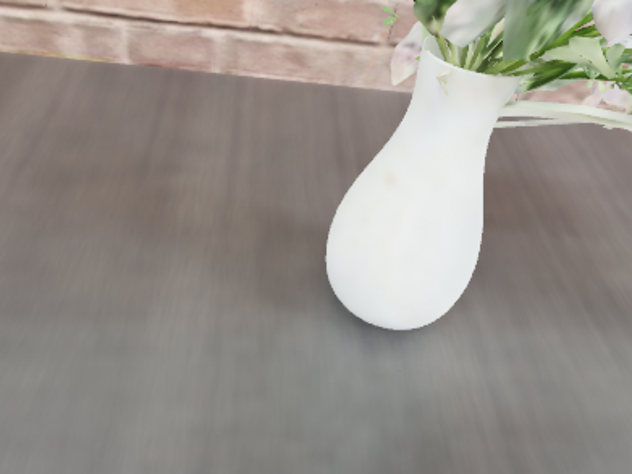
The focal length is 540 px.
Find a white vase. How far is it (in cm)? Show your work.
Location: (421, 258)
Endpoints: (368, 164), (483, 215)
Span in pixels = √((483 − 368)² + (215 − 164)²) = 126 px
Real span ≈ 7.9 cm
Depth = focal length × real span / span in pixels = 540 × 7.9 / 126 = 33.9 cm
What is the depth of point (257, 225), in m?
0.48
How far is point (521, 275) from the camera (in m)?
0.46
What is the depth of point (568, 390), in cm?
38.1
